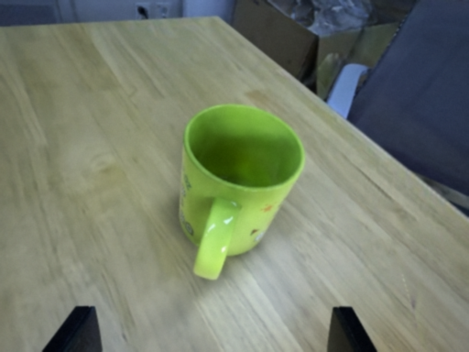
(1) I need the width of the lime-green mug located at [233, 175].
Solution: about 7.8 centimetres
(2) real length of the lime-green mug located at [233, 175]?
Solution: about 12.3 centimetres
